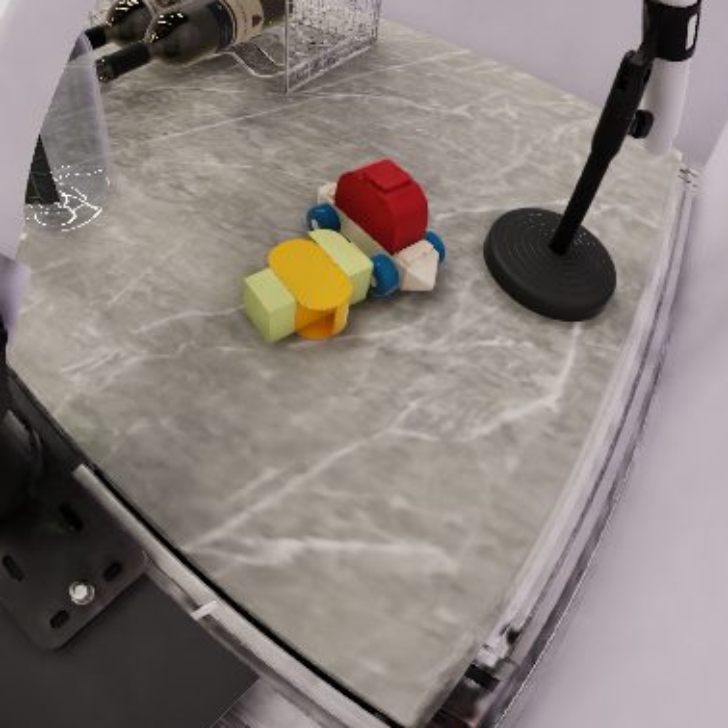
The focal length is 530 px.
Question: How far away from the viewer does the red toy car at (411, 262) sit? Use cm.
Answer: ~35.3 centimeters

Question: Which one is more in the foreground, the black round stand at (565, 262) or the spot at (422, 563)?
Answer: the spot at (422, 563)

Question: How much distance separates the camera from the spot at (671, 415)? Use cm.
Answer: ~35.3 centimeters

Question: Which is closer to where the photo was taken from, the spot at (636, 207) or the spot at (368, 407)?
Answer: the spot at (368, 407)

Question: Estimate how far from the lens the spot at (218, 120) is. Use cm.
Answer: ~47.8 centimeters

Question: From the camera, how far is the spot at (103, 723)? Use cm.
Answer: ~17.9 centimeters

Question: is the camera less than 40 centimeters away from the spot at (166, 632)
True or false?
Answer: true

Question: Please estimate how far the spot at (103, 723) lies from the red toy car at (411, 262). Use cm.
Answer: ~32.0 centimeters

